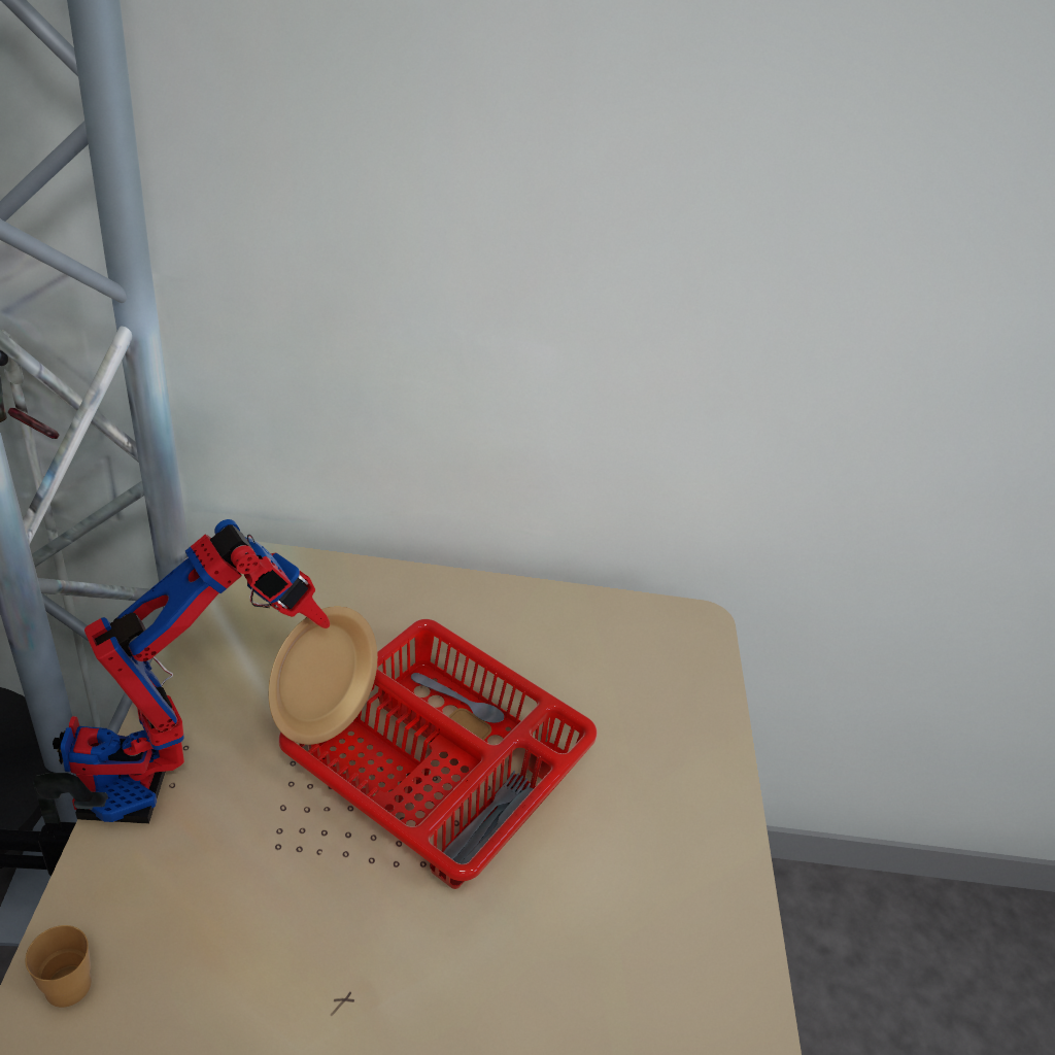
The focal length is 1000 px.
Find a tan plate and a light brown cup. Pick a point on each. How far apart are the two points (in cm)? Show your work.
Tan plate: pixel (330, 688), depth ≈ 120.6 cm
Light brown cup: pixel (48, 954), depth ≈ 97.2 cm
Offset across the image ≈ 31.6 cm
Depth offset = 120.6 - 97.2 = 23.4 cm
Distance = √(offset across the image² + depth offset²) = √(31.6² + 23.4²) = 39.3 cm
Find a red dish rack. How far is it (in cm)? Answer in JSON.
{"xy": [468, 739], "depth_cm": 119.1}
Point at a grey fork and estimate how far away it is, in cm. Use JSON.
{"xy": [472, 828], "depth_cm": 115.9}
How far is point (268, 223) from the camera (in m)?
1.274
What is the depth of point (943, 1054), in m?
1.800
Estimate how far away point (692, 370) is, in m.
1.376
